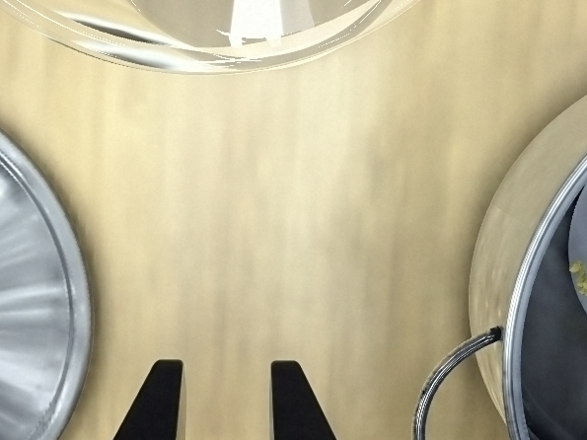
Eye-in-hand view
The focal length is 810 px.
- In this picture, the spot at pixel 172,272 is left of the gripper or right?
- Left.
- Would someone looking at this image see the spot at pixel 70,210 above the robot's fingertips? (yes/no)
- Yes.
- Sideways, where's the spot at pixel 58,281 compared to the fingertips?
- 45 mm left.
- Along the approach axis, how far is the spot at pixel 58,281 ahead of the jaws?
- 65 mm.
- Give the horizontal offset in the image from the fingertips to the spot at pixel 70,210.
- 42 mm left.
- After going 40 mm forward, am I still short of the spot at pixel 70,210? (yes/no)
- Yes.
